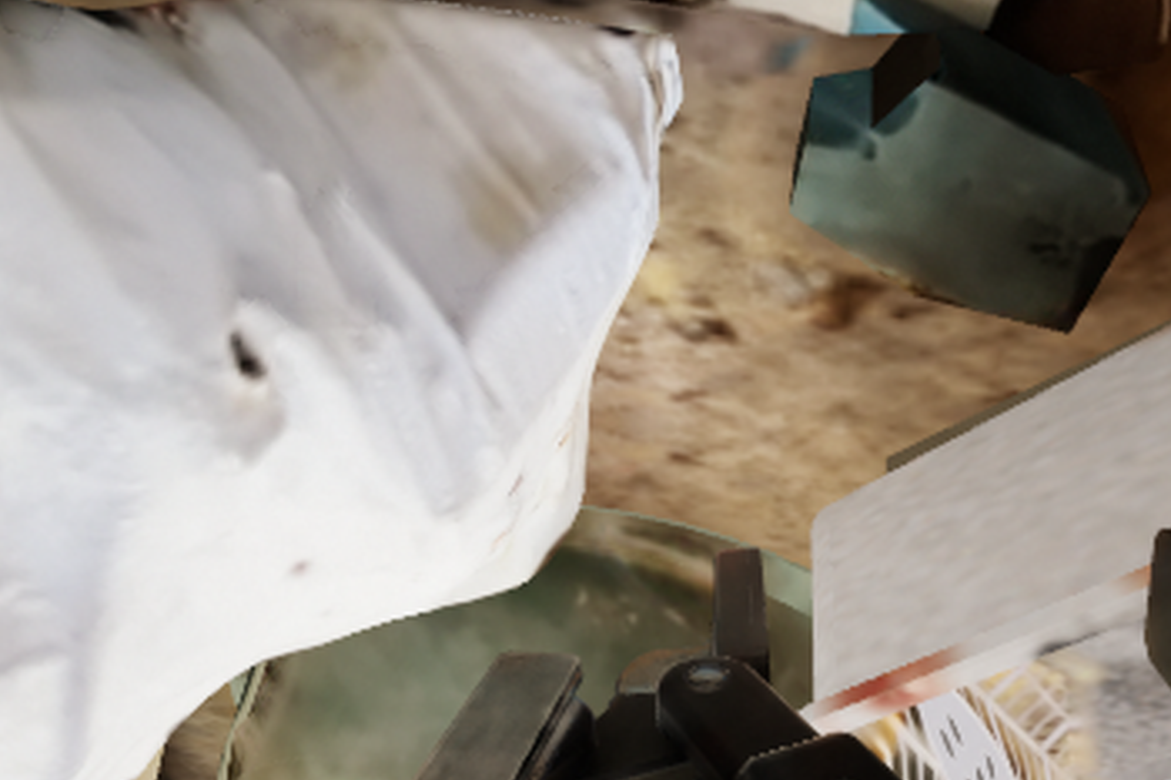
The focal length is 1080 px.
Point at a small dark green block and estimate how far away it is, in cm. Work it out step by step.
Location: (935, 205)
Endpoints: (809, 98), (1120, 247)
Size in pixels = √((1120 − 809)² + (247 − 98)²) = 345 px
Real size ≈ 14.2 cm
Depth = focal length × real size / size in pixels = 1080 × 14.2 / 345 = 44.5 cm
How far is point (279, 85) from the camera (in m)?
0.386
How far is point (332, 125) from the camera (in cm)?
38.8
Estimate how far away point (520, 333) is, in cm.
40.2
